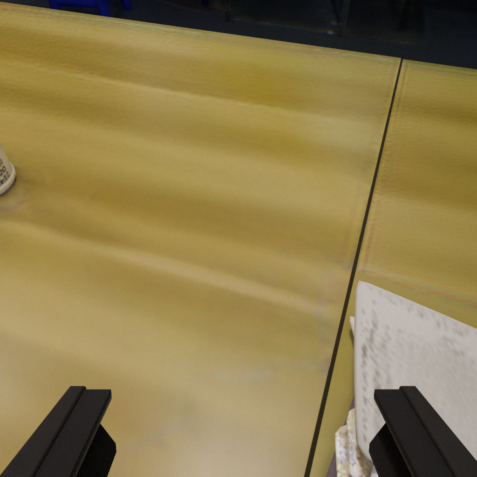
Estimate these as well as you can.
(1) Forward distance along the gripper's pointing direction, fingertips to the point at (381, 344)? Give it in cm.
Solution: Something like 19.7cm.
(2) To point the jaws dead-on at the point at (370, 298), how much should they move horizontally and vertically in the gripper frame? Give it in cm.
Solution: Go 11.6cm right and 6.6cm down.
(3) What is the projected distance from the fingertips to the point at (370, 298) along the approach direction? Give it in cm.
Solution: About 23.5cm, forward only.
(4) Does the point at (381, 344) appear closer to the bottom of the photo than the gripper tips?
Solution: No.
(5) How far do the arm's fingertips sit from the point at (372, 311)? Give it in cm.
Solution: About 26.2cm straight-line.
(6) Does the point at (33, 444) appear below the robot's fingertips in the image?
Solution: Yes.
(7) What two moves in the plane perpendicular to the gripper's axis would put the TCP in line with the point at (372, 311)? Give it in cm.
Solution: The gripper should go 11.5cm right and 7.3cm down.
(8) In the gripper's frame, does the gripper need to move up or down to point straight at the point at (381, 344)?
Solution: It's down in the gripper's frame.
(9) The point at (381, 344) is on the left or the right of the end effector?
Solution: The answer is right.
